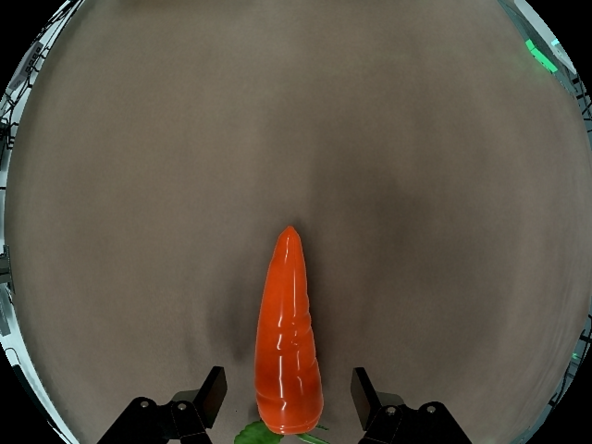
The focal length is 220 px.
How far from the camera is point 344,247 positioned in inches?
5.17

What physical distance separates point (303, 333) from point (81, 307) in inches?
8.56

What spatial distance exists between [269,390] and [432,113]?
8.43 inches

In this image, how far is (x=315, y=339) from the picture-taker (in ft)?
0.43

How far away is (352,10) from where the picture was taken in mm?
132

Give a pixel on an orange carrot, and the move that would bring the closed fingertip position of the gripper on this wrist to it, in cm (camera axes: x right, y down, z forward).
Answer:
[284, 299], offset (-0.1, -6.0, -1.7)

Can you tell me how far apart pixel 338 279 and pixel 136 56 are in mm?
270

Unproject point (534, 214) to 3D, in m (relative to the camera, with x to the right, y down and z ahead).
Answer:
(0.249, -0.008, 0.132)

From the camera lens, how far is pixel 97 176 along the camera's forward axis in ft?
0.43

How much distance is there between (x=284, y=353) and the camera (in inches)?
3.81

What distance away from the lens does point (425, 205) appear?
0.432 ft

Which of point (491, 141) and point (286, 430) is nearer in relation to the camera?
point (286, 430)

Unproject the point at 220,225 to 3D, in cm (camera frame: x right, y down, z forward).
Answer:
(-4.7, 0.2, 13.1)

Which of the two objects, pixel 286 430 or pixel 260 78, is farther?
pixel 260 78

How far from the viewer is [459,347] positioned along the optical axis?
0.430 feet

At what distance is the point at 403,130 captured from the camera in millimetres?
132

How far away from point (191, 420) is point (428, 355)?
6.66 inches
